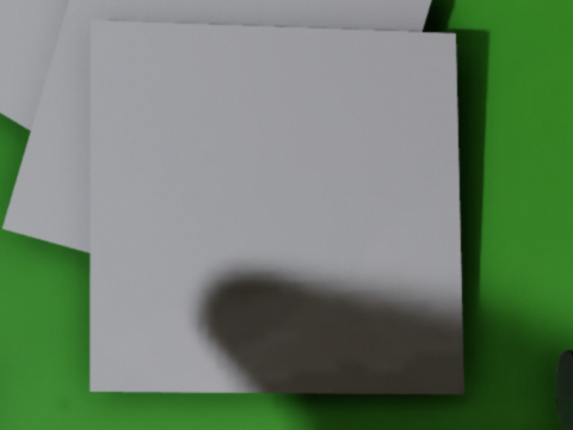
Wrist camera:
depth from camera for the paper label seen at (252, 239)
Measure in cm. 12.2 centimetres
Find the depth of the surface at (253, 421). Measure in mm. 124 millimetres
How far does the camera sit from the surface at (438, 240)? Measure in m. 0.122 metres
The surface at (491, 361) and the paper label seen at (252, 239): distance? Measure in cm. 3.6 centimetres
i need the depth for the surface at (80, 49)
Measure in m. 0.124 metres
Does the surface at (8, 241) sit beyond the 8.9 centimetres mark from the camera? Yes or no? Yes
